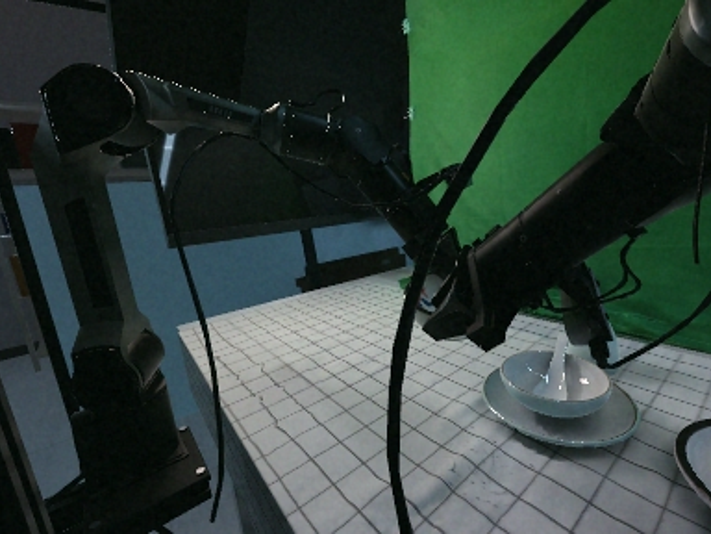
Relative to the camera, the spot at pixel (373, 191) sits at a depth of 42 cm.
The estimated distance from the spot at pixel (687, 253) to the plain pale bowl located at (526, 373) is 35 cm.
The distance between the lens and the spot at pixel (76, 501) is 42 cm.
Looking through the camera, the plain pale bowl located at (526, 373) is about 46 cm away.
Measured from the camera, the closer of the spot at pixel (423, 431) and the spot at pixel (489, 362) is the spot at pixel (423, 431).
